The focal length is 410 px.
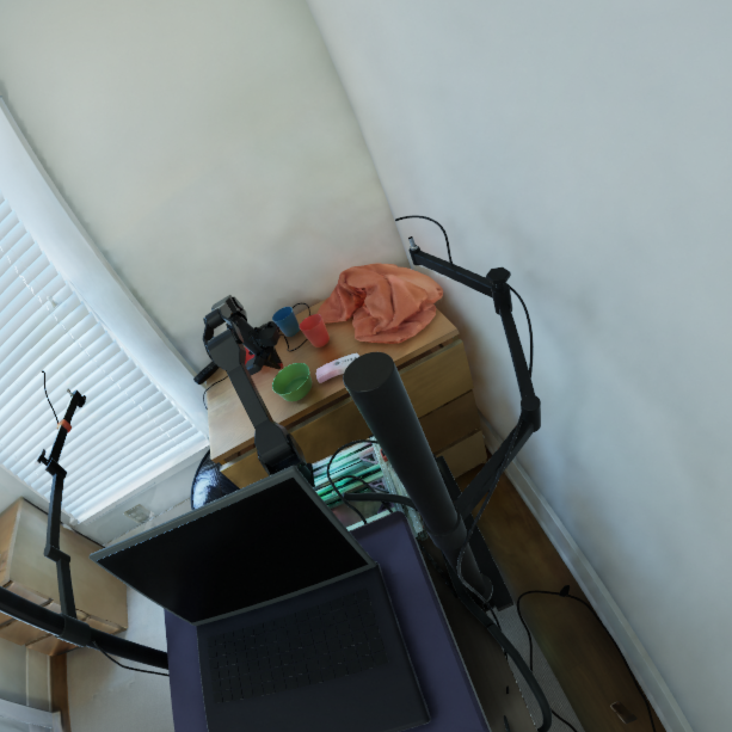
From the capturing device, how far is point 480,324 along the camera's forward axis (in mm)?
1111

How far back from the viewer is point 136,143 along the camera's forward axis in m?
0.961

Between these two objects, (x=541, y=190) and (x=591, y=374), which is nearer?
(x=541, y=190)

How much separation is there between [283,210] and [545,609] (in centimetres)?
161.4

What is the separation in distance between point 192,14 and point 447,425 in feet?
5.106

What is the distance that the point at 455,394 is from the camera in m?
1.252

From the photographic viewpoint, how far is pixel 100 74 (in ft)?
2.595

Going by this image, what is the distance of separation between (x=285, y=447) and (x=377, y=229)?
90.7 centimetres

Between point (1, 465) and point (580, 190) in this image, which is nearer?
point (580, 190)

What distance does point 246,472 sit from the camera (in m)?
1.147

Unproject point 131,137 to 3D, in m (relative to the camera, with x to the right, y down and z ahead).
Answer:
(-0.694, -0.694, 0.945)

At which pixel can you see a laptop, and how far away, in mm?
(295,564), 500 mm

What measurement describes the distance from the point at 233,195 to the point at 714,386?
1.293m

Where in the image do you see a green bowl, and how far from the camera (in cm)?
[294,379], 119.9 cm

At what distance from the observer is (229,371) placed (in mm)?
862

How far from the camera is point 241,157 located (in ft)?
3.643

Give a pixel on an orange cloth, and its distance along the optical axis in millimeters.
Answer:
(382, 315), 1160 millimeters

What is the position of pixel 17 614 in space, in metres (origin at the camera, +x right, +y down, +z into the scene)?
(-0.478, 0.319, 0.327)

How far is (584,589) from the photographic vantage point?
1.101 meters

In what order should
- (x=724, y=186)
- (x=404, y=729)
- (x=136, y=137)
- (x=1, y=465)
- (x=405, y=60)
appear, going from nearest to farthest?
(x=724, y=186) → (x=404, y=729) → (x=405, y=60) → (x=136, y=137) → (x=1, y=465)
